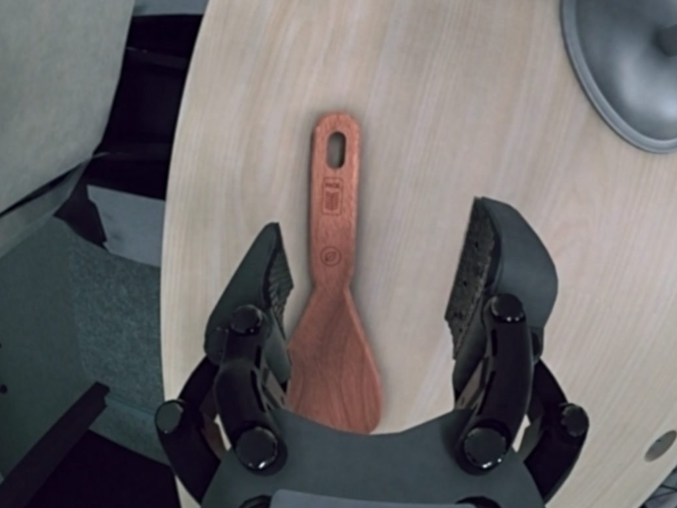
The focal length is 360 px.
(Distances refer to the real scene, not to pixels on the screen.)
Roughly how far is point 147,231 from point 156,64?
286mm

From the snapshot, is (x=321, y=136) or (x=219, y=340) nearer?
(x=219, y=340)

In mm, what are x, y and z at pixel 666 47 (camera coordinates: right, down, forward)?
(195, -130, 122)

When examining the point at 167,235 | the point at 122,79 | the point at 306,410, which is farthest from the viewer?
the point at 122,79

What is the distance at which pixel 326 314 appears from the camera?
8.24 inches

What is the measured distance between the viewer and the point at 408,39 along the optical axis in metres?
0.168

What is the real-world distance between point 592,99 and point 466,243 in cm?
15.6

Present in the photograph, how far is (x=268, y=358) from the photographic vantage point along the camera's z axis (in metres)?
0.091

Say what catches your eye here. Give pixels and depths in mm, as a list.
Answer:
- brown wooden rice paddle (315, 351): 218 mm
- silver metal utensil stand (655, 72): 135 mm

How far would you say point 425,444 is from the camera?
0.061 metres

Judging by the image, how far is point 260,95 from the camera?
0.604ft

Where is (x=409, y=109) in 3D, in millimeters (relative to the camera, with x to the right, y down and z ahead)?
(38, -79, 180)

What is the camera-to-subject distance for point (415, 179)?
0.191 meters

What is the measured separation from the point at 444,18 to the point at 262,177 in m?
0.138

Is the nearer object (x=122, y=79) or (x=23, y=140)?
(x=23, y=140)

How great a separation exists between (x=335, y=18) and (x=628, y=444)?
44.8cm

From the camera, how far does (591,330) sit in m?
0.207

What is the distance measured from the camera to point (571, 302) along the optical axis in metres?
0.202
